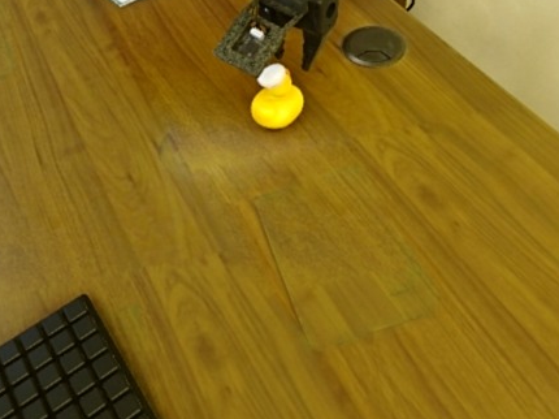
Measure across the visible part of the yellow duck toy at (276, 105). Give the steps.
Real span ≈ 6.2 cm
Opposite edges: (272, 127), (285, 67)
Apparent span = √((285 - 272)² + (127 - 67)²) = 61 px
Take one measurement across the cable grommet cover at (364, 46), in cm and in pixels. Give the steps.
Real span ≈ 6.9 cm
Opposite edges: (342, 46), (405, 46)
Apparent span = 405 - 342 = 63 px
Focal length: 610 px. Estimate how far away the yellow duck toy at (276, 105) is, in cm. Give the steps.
Depth = focal length · real span / apparent span = 610 · 6.2 / 61 = 62.0 cm
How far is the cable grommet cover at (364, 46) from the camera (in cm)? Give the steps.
Depth = focal length · real span / apparent span = 610 · 6.9 / 63 = 66.8 cm
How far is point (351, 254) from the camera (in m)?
0.516
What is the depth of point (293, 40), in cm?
70.7
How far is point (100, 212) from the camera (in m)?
0.572
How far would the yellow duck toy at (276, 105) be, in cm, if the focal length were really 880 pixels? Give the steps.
Depth = focal length · real span / apparent span = 880 · 6.2 / 61 = 89.4 cm
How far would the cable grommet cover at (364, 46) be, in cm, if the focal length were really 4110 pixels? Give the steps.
Depth = focal length · real span / apparent span = 4110 · 6.9 / 63 = 450.1 cm
